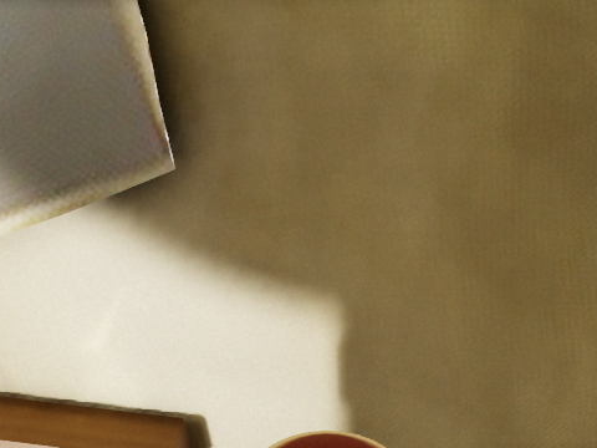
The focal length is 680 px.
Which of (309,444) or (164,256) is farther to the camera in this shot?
(164,256)

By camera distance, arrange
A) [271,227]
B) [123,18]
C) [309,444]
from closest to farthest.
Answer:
[309,444] → [123,18] → [271,227]

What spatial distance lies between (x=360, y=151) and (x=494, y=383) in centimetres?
6.0

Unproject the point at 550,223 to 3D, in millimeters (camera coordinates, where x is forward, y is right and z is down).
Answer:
(135, 50, 0)

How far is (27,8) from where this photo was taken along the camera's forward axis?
0.382 ft

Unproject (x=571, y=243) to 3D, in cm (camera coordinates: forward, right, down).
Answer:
(13.7, 5.5, 0.4)

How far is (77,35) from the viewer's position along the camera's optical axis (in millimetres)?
117

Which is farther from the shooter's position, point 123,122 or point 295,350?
point 295,350

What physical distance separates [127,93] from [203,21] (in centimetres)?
1.9

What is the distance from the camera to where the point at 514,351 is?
14.5cm

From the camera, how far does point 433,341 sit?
0.14 metres

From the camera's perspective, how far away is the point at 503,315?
0.467ft

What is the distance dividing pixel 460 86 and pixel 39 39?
0.07 metres

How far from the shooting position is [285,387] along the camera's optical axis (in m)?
0.15

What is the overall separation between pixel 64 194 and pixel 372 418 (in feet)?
0.27

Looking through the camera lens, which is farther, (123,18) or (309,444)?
(123,18)

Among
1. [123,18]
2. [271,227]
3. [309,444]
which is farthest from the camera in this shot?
[271,227]

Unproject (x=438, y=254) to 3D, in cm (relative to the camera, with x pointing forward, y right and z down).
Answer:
(13.8, 2.8, 0.6)

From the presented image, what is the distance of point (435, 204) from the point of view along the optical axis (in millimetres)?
134

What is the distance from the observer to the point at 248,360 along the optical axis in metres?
0.15

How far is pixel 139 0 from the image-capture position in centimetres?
12.1
